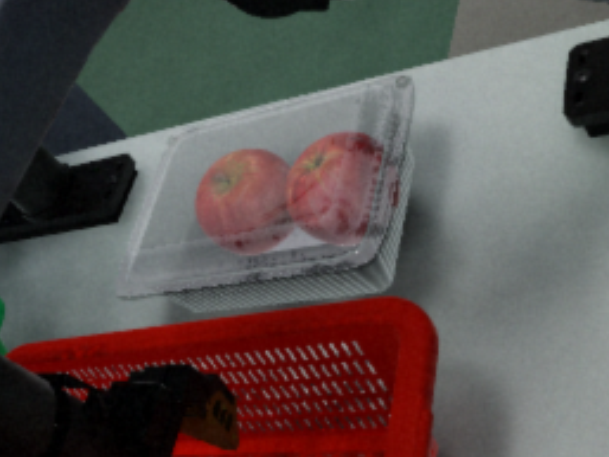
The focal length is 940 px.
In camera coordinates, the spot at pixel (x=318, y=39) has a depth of 225.8 cm.
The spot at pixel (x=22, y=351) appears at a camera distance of 66.5 cm.
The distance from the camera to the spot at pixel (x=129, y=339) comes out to 61.2 cm.
